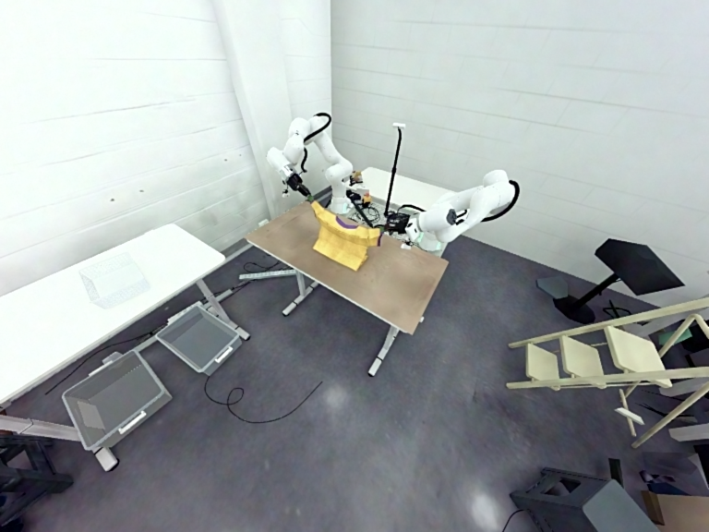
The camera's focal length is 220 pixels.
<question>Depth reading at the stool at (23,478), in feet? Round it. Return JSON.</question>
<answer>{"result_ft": 3}</answer>
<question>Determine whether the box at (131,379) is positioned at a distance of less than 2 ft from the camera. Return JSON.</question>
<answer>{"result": false}</answer>
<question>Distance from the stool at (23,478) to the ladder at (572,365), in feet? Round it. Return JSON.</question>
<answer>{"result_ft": 10}</answer>
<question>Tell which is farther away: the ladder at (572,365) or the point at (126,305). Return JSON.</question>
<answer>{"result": "ladder at (572,365)"}</answer>
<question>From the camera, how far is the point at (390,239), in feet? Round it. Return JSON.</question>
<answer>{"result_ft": 5}</answer>
